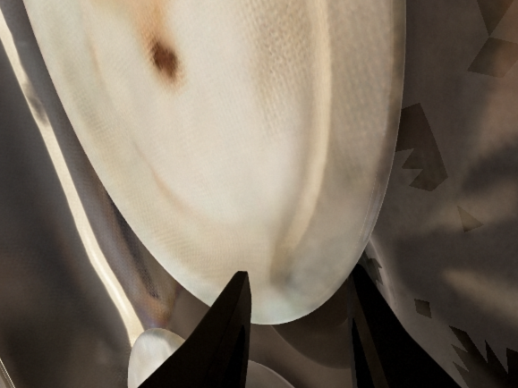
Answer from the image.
The arm's lateral step to align the jaws with the point at column 80, row 70 is 101 mm left.
Aligning the TCP with the point at column 154, row 364 requires a shift to the left.
Along the gripper's pointing direction, the point at column 80, row 70 lies ahead of the fingertips by 108 mm.
The approach-axis offset between the TCP and the point at column 154, row 364 is 17 mm.
